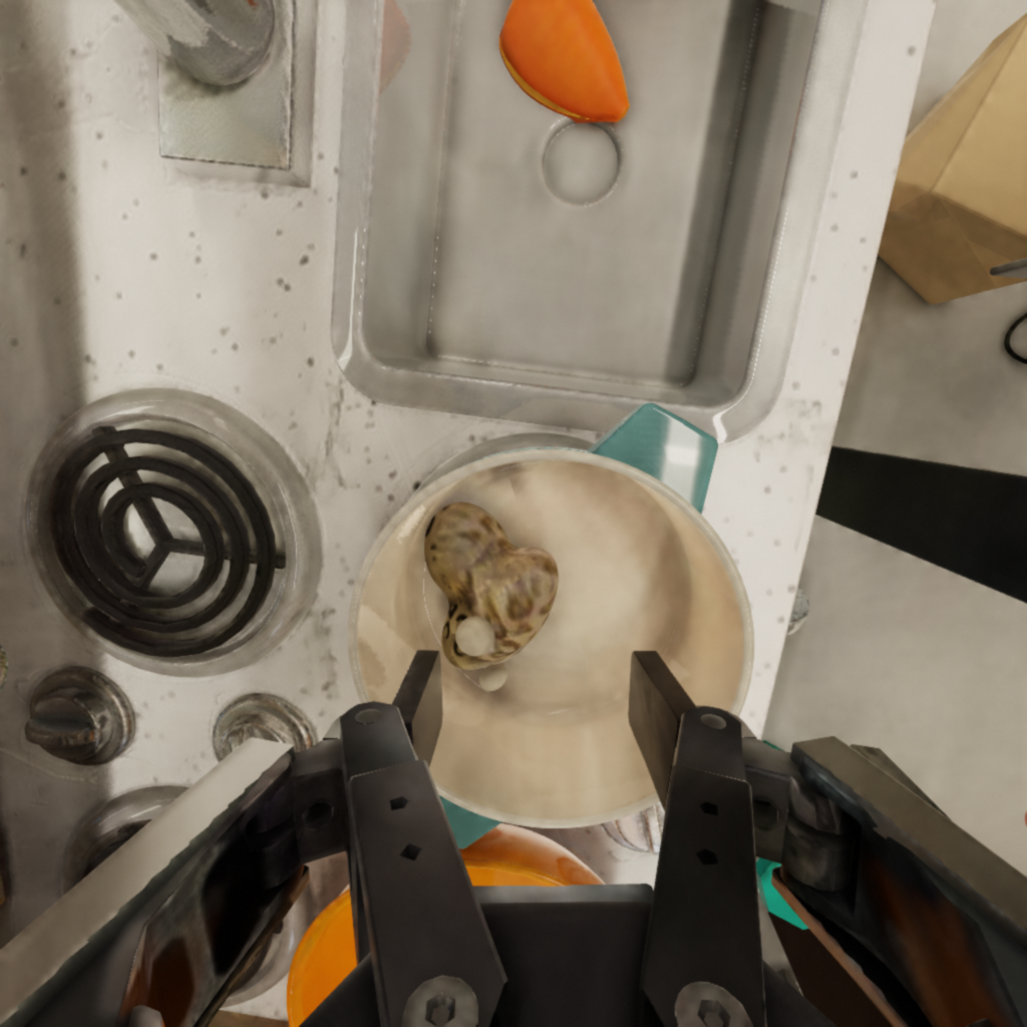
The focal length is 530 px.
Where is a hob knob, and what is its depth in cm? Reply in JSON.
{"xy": [88, 725], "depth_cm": 25.7}
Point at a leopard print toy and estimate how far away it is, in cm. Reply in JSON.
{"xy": [488, 619], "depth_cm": 18.6}
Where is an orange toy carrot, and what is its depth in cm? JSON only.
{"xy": [548, 38], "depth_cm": 23.9}
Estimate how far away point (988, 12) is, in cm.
64.7
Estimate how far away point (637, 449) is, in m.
0.15
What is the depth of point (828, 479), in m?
0.56
